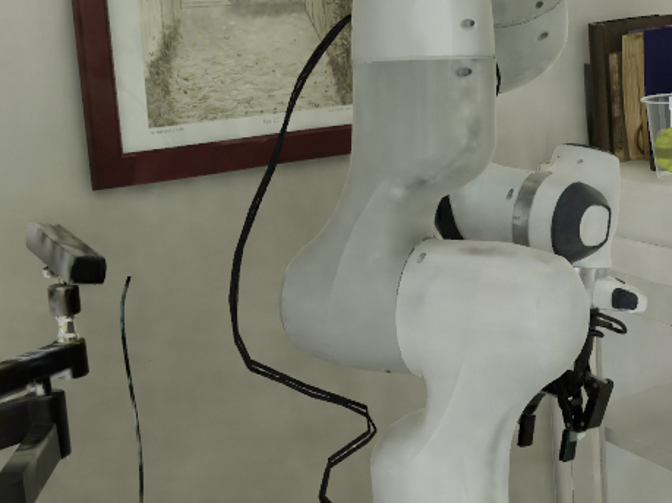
Looking through the camera, the surface at column 249, row 329 is about 1.60 m away.
The depth at the small worn book at column 617, row 129 is 1.73 m.
From the lens, the surface at column 647, row 217 is about 1.58 m away.
The range from the camera to the surface at column 584, row 171 is 1.22 m.
The camera sees the surface at column 357, row 263 at a depth of 0.88 m.
